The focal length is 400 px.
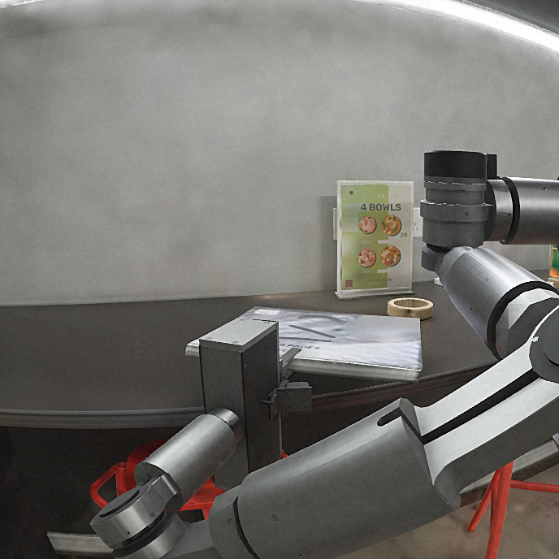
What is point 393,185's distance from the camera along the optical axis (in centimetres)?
101.3

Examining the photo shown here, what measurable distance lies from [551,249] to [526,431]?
3.955 ft

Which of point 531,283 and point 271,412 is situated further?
point 271,412

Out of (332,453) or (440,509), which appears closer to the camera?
(440,509)

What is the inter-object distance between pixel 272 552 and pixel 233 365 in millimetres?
182

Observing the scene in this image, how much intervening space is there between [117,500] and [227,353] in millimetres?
148

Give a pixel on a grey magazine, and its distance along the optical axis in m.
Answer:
(351, 344), 0.529 m

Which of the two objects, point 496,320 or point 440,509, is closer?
point 440,509

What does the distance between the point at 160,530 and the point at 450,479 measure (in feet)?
0.577

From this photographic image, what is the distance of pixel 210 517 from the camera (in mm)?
182

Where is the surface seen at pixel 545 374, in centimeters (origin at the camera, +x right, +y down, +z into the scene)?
(10.8, 4.0, 13.6)

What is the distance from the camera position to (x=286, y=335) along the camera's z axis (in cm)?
58.2

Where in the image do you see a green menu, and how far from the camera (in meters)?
(369, 255), 1.045 meters

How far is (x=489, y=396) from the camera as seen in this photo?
0.152 meters

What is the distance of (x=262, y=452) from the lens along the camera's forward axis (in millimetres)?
365

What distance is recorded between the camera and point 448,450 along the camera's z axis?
0.143 metres

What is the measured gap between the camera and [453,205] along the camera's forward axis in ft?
1.293

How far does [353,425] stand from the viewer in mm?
174

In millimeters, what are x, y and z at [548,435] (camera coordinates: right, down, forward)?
(106, 64, 127)
